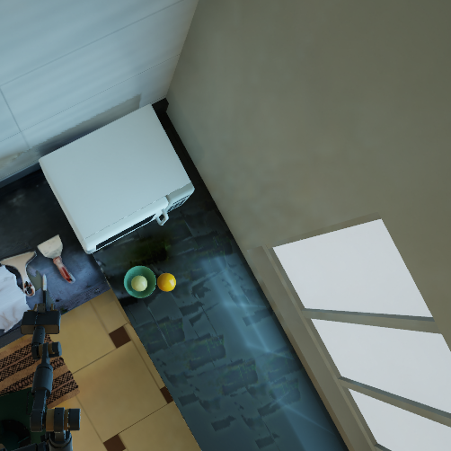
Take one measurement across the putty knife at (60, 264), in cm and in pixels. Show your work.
True size ≈ 20.5 cm
Opposite edges: (46, 239), (70, 282)
Apparent size = √((70 - 46)² + (282 - 239)²) = 49 px
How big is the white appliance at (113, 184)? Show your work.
True size ≈ 46.3 cm
Opposite edges: (63, 210), (176, 153)
Apparent size = √((176 - 63)² + (210 - 153)²) = 127 px
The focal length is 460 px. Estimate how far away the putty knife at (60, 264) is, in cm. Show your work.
Depth = focal length · true size / apparent size = 460 · 20.5 / 49 = 192.4 cm
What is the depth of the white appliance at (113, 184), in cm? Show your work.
Depth = focal length · true size / apparent size = 460 · 46.3 / 127 = 167.7 cm
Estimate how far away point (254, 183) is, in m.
1.514
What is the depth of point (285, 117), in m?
1.153
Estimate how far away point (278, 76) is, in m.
1.093
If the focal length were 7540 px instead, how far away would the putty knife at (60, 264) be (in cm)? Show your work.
Depth = focal length · true size / apparent size = 7540 · 20.5 / 49 = 3154.5 cm
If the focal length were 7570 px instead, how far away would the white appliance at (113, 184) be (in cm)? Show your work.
Depth = focal length · true size / apparent size = 7570 · 46.3 / 127 = 2759.8 cm
